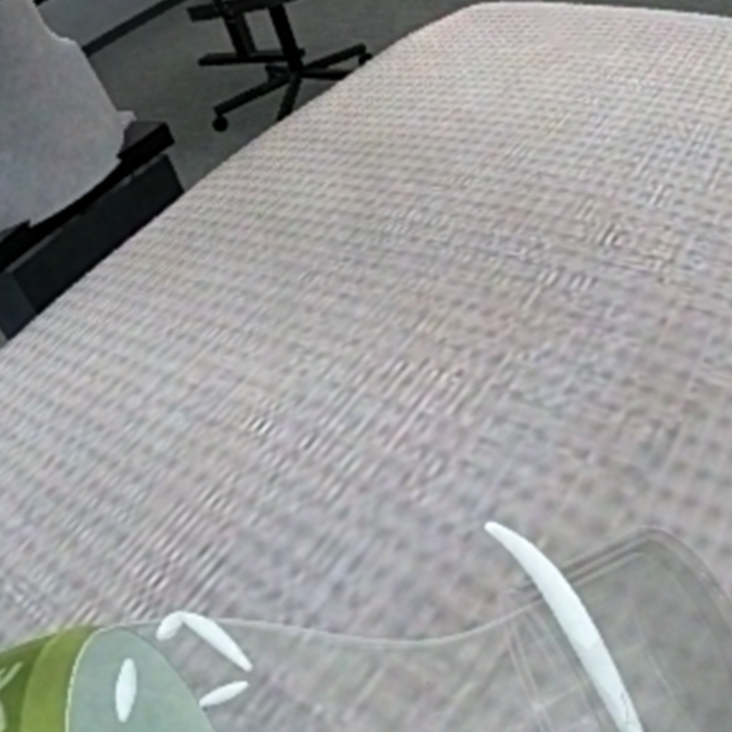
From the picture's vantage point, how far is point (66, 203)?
450 mm

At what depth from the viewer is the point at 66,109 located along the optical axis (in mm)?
443

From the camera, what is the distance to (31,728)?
0.177 ft

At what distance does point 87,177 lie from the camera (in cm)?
45.7

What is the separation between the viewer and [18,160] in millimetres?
427

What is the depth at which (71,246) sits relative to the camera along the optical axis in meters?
0.46

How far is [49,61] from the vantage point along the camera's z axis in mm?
429

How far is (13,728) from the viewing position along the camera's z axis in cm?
5.4
